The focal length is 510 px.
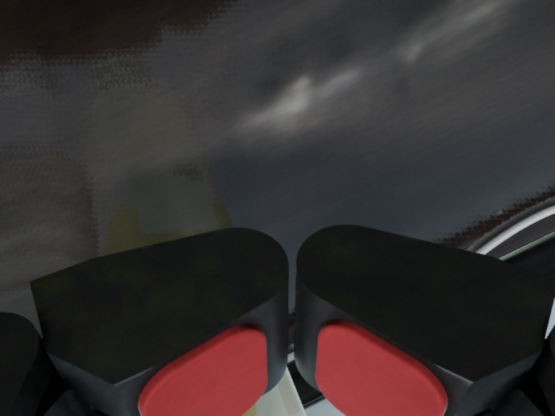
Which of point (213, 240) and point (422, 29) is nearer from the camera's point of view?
point (213, 240)

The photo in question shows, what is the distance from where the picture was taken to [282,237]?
0.262m

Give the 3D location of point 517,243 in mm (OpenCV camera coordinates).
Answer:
(174, 26, 368)

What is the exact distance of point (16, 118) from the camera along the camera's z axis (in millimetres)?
163

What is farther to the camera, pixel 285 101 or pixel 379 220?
pixel 379 220

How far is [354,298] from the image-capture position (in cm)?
10.8

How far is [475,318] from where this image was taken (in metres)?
0.104

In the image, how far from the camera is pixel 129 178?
0.198m

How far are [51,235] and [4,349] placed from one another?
0.116 meters

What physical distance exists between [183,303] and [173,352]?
1.2 centimetres

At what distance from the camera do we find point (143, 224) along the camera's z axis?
22.0 cm

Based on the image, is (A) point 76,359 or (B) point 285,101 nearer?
(A) point 76,359

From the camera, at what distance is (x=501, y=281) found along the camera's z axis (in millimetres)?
111

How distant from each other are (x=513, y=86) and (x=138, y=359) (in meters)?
0.214

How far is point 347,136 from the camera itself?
223 mm

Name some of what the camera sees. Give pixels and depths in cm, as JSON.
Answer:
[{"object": "white cord", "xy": [509, 232], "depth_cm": 34.1}]

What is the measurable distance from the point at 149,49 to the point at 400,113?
11.4 cm

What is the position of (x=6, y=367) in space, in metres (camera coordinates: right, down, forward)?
(-0.051, 0.030, 0.095)
